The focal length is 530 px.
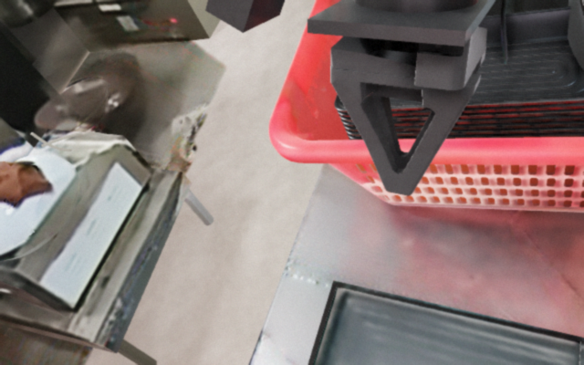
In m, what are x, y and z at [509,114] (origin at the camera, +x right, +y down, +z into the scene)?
(0.157, -0.049, 0.384)

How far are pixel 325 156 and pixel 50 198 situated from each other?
3.525 ft

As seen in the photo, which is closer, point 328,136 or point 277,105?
point 277,105

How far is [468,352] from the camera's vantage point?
0.37 meters

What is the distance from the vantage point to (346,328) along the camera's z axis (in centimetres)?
41.2

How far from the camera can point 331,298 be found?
0.43m

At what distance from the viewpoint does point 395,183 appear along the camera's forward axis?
0.29 m

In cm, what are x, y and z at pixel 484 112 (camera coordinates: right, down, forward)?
(14.2, -5.1, 39.2)

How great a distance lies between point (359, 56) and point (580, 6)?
23.7 centimetres

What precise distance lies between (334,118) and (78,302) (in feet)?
3.69

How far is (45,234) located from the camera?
129.3 cm

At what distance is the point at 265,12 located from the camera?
287 mm

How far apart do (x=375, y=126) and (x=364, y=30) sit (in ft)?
0.22

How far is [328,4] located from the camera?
21.68 inches

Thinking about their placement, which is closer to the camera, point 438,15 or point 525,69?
point 438,15

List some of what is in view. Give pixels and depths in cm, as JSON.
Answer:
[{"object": "black rectangular tray", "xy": [558, 111], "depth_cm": 37.0}]

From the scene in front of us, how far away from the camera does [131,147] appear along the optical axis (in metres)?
1.50

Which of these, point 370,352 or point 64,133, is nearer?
point 370,352
